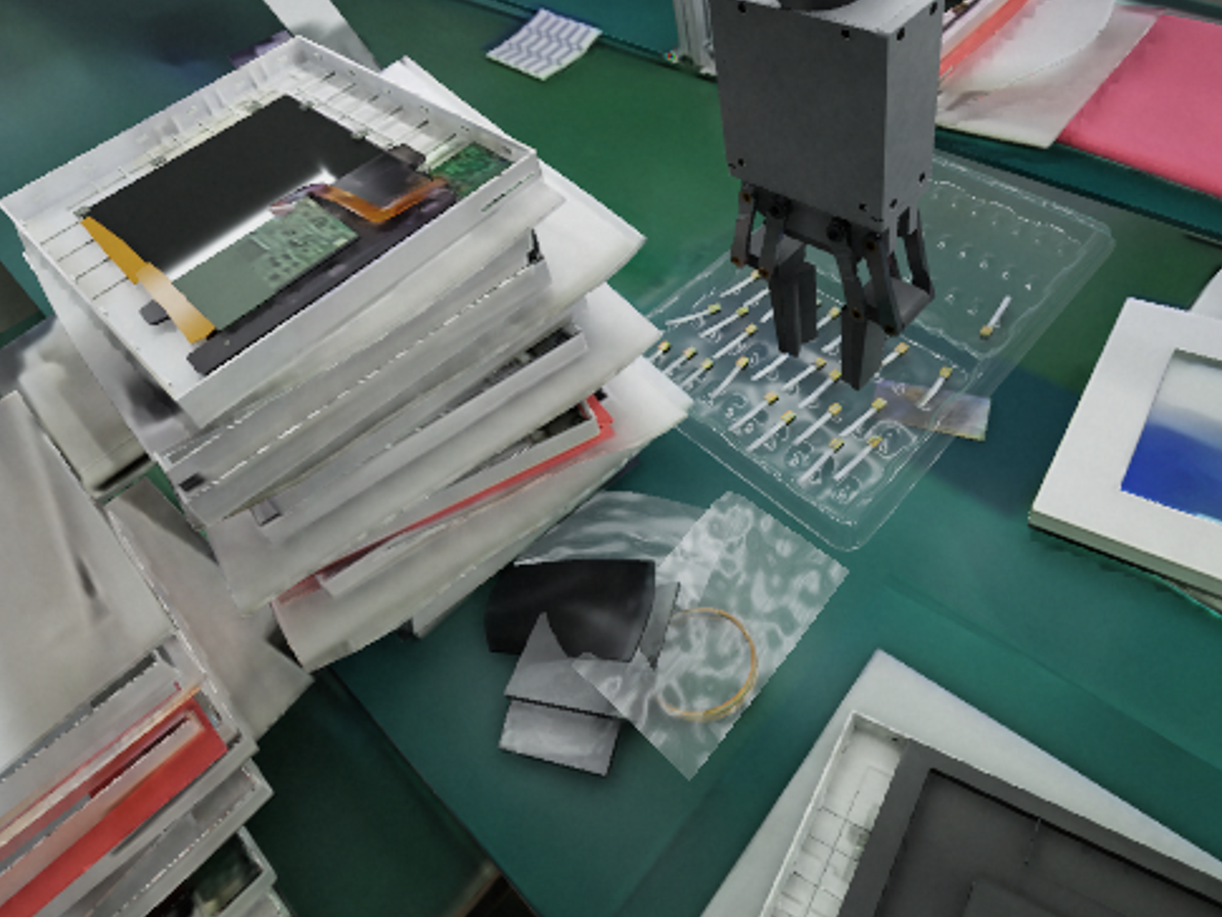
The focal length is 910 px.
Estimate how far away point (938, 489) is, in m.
0.755
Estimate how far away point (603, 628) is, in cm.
68.9
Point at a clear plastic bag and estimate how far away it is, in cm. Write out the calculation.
Location: (724, 547)
Opposite edges: (630, 722), (796, 532)
Span in the image = √((796 − 630)² + (722 − 532)²) = 252 px
Physical span ≈ 19.9 cm
Distance from the camera = focal length × physical span ÷ span in the image = 910 × 19.9 ÷ 252 = 71.9 cm
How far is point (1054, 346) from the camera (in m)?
0.839
